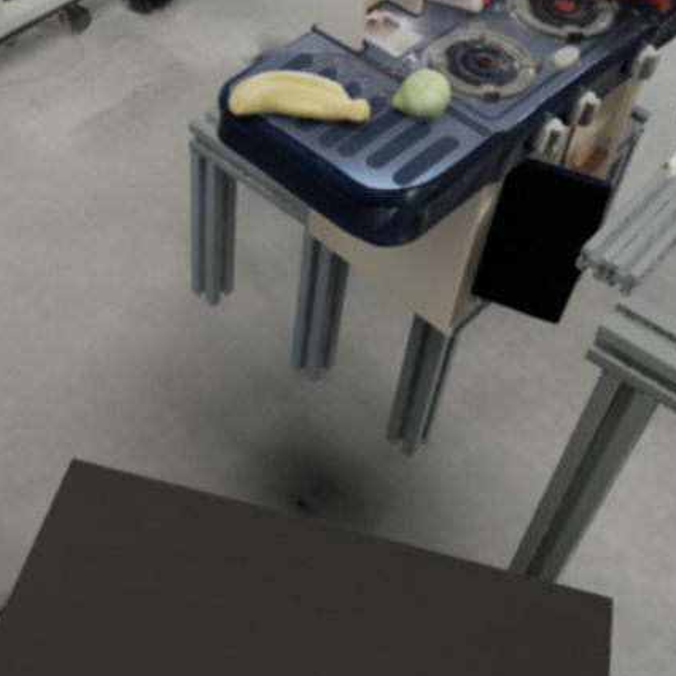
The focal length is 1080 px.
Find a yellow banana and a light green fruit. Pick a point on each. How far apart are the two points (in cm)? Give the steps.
Yellow banana: pixel (333, 104), depth ≈ 77.5 cm
Light green fruit: pixel (431, 89), depth ≈ 77.8 cm
Difference across the image ≈ 7.2 cm
Depth difference = 77.8 - 77.5 = 0.3 cm
Total distance = √(difference across the image² + depth difference²) = √(7.2² + 0.3²) = 7.2 cm
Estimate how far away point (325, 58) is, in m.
0.85
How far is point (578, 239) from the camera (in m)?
0.87
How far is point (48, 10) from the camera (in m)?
1.64
